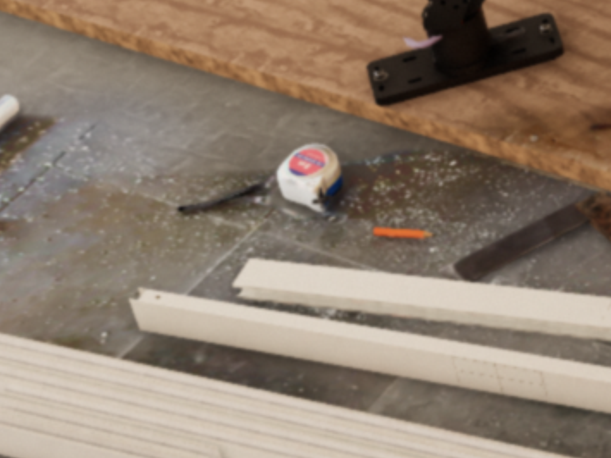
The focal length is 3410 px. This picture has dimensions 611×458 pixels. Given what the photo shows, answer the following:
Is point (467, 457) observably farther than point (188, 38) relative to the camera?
No

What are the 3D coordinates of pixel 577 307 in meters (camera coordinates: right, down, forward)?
(0.252, 0.073, 3.165)

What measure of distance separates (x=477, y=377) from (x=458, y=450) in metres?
0.125

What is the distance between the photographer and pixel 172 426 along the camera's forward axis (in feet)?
10.355

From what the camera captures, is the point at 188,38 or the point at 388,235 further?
the point at 188,38

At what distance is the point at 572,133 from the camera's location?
3367mm

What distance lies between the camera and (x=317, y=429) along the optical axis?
310.4cm

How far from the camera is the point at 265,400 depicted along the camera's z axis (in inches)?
124.20

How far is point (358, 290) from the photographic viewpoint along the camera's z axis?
3264 millimetres

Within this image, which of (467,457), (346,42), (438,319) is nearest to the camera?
(467,457)

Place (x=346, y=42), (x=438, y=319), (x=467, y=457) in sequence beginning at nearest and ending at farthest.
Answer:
(x=467, y=457) → (x=438, y=319) → (x=346, y=42)

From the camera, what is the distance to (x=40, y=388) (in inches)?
127.20

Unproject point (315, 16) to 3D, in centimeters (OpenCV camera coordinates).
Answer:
(1.1, -22.7, 364.0)

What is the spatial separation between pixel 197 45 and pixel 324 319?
0.542 meters

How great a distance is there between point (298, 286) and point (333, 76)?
0.333 m

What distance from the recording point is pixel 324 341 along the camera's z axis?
3.200 m

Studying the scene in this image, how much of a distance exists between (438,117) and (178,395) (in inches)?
17.56

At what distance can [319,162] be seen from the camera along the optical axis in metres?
3.413

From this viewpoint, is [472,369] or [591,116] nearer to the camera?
[472,369]

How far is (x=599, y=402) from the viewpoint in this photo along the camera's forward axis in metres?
3.063

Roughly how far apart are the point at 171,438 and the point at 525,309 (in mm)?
353

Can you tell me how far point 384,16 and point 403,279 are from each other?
443 mm

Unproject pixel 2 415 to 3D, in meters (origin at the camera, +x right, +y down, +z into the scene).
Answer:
(-0.285, 0.176, 3.214)
